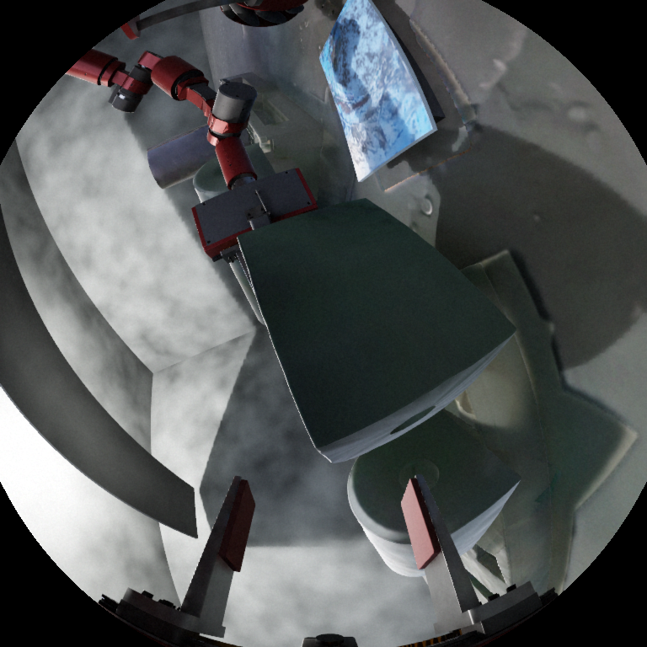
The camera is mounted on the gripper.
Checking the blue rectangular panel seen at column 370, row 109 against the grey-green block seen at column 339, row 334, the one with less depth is the grey-green block.
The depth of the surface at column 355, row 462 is 26.5 cm.
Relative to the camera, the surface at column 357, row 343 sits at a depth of 14.9 cm.
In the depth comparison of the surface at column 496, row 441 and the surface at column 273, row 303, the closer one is the surface at column 273, row 303.
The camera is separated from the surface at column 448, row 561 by 5.1 cm.
